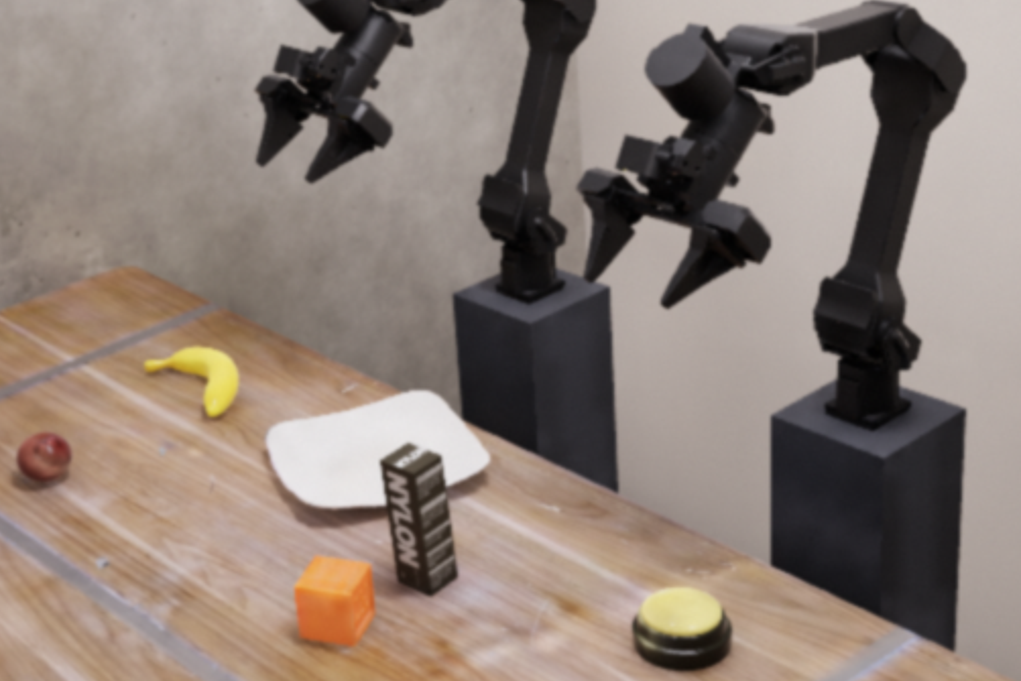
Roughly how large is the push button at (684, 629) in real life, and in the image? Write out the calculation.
True span ≈ 8.4 cm
Opposite edges: (632, 629), (732, 629)
Span in pixels = 732 - 632 = 100 px
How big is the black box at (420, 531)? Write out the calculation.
True span ≈ 14.6 cm
Opposite edges: (408, 441), (429, 597)
Span in pixels = √((429 - 408)² + (597 - 441)²) = 157 px
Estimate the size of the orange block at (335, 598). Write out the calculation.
True span ≈ 7.5 cm
Opposite edges: (329, 642), (341, 559)
Span in pixels = √((341 - 329)² + (642 - 559)²) = 84 px
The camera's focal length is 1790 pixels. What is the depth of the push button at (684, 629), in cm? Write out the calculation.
Depth = focal length × true span / span in pixels = 1790 × 8.4 / 100 = 150.4 cm
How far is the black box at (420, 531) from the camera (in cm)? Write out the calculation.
Depth = focal length × true span / span in pixels = 1790 × 14.6 / 157 = 166.5 cm
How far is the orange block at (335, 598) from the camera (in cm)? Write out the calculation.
Depth = focal length × true span / span in pixels = 1790 × 7.5 / 84 = 159.8 cm
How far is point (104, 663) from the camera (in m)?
1.62
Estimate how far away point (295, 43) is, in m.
2.58
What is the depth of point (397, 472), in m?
1.63
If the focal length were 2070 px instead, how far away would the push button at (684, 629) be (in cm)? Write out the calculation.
Depth = focal length × true span / span in pixels = 2070 × 8.4 / 100 = 173.9 cm
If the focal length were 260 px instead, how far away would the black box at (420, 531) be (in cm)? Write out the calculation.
Depth = focal length × true span / span in pixels = 260 × 14.6 / 157 = 24.2 cm
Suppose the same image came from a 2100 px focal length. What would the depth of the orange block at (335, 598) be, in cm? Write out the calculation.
Depth = focal length × true span / span in pixels = 2100 × 7.5 / 84 = 187.5 cm
